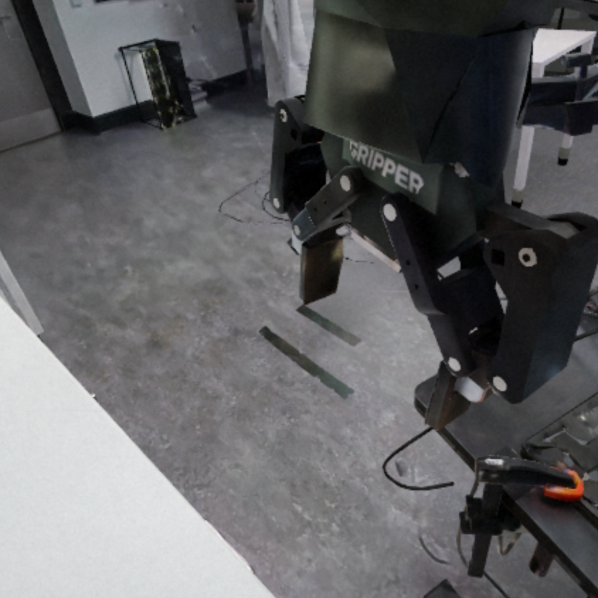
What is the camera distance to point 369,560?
1.320m

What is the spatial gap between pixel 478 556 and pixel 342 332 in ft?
4.431

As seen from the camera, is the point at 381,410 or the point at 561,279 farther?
the point at 381,410

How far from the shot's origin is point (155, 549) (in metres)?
0.499

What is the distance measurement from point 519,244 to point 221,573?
1.469 ft

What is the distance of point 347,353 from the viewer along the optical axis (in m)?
1.889

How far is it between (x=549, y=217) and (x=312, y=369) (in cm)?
172.3

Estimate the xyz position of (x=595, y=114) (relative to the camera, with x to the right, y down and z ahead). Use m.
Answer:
(0.296, -0.184, 0.462)

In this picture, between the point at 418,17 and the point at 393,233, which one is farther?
the point at 393,233

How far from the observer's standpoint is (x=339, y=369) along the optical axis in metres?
1.833

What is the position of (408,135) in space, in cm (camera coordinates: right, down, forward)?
(3.2, -4.7, 13.6)

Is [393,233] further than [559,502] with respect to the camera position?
No

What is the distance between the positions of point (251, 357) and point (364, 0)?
72.62 inches

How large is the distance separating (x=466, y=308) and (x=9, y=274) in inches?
77.22

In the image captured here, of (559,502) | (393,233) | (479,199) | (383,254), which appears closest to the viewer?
(479,199)

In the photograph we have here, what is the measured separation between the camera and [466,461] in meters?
0.599

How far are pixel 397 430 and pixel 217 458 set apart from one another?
57.3 cm

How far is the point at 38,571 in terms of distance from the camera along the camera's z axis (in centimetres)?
49.6

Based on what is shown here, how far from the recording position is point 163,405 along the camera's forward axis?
179.8 centimetres

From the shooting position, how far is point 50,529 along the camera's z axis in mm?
527

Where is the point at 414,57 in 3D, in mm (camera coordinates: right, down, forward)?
(31, -64, 124)

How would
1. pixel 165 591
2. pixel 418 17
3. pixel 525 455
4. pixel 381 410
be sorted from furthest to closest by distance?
pixel 381 410 → pixel 525 455 → pixel 165 591 → pixel 418 17

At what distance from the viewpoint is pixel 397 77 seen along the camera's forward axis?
0.417 feet
